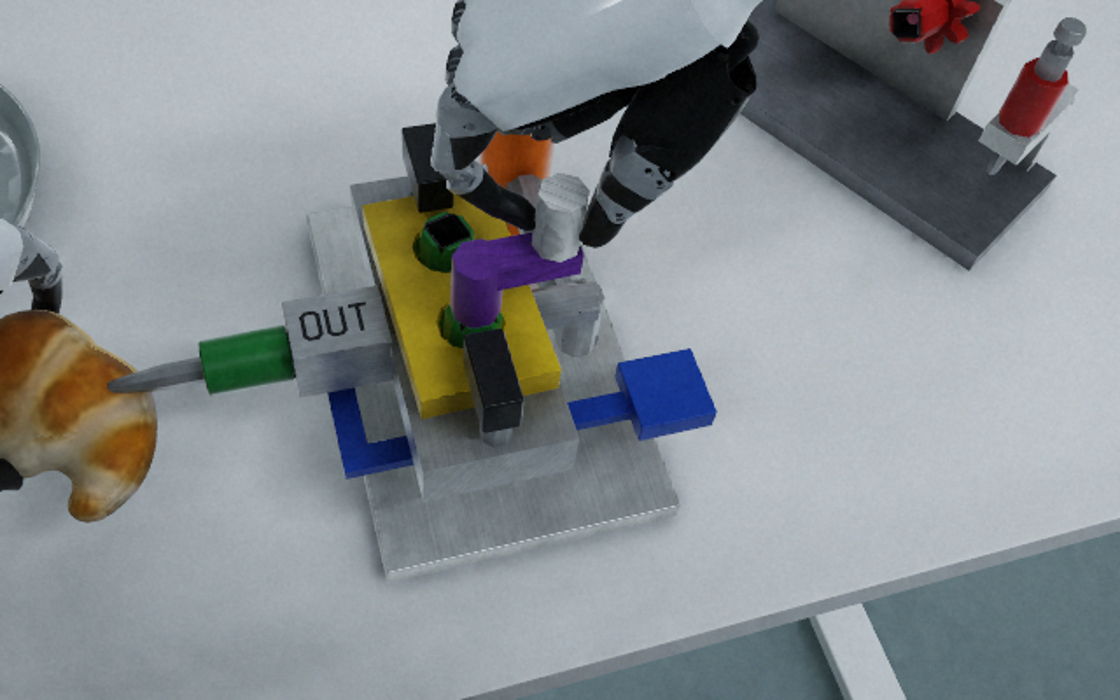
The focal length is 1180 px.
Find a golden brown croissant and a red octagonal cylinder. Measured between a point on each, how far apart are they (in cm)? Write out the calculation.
Golden brown croissant: at (118, 445), depth ≈ 47.4 cm
Red octagonal cylinder: at (1024, 111), depth ≈ 60.6 cm
Gap in the image plane ≈ 44.8 cm
Depth gap = 60.6 - 47.4 = 13.2 cm
Straight-line distance = √(gap in the image plane² + depth gap²) = √(44.8² + 13.2²) = 46.7 cm
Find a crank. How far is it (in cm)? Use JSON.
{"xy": [494, 268], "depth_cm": 44.4}
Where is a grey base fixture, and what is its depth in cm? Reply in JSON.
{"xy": [497, 475], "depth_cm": 47.8}
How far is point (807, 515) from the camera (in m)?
0.566
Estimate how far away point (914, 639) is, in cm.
132.9
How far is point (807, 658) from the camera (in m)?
1.305
